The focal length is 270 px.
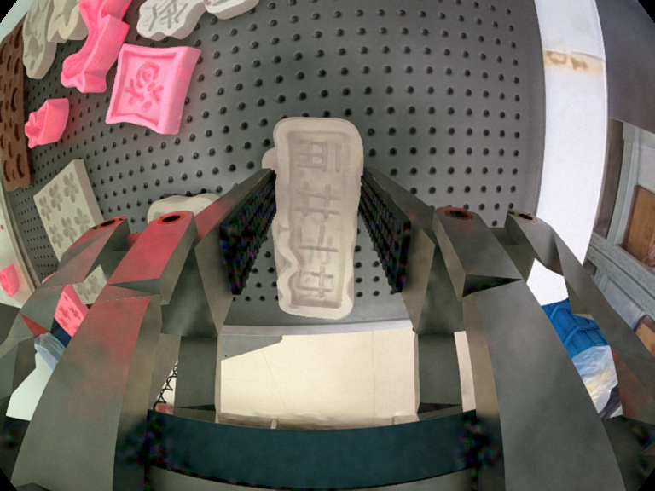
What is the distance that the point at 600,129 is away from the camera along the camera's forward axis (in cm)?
13.1

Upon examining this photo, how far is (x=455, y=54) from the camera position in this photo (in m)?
0.126

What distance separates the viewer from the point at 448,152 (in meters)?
0.155

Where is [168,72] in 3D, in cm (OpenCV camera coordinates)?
(-10.2, -11.1, 12.9)

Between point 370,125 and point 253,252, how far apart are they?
4.44 inches

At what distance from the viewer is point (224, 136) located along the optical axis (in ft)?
0.519

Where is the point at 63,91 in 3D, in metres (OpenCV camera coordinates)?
(-0.241, -0.141, 0.135)

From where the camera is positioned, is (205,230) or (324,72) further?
(324,72)

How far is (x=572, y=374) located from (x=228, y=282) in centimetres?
6.8

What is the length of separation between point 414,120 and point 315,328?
17.9 centimetres

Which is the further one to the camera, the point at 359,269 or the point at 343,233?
the point at 359,269

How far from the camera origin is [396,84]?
139 mm

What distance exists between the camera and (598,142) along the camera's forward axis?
0.136 meters

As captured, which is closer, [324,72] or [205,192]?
[324,72]

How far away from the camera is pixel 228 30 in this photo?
126 mm

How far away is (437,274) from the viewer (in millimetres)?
49

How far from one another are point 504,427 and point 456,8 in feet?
0.660

